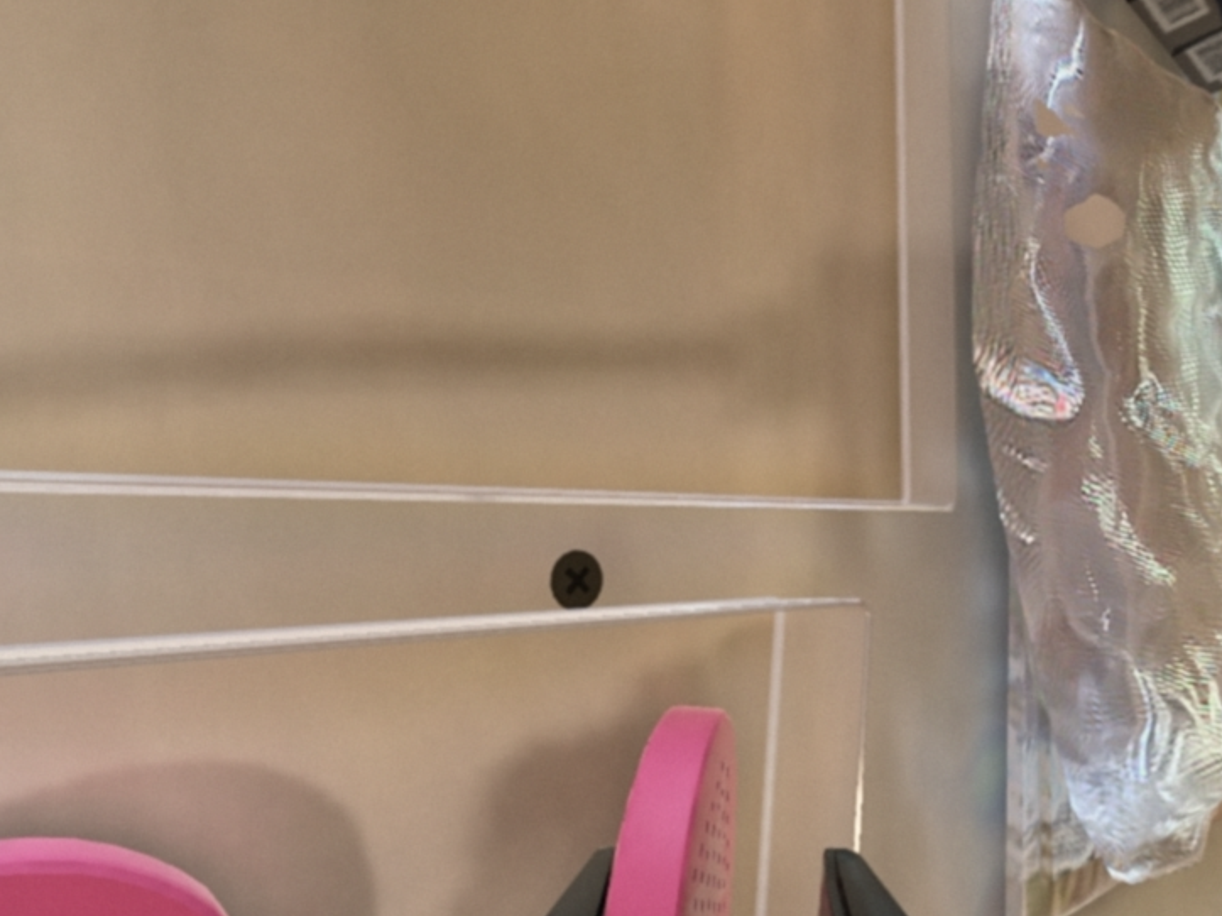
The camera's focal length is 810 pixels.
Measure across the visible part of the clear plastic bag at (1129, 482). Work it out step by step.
True size ≈ 21.5 cm
Endpoints: (1123, 35), (1136, 882)
Size in pixels = √((1136 - 1123)² + (882 - 35)²) = 847 px
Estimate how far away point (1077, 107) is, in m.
0.203
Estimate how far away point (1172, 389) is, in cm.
21.8
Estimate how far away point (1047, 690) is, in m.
0.172
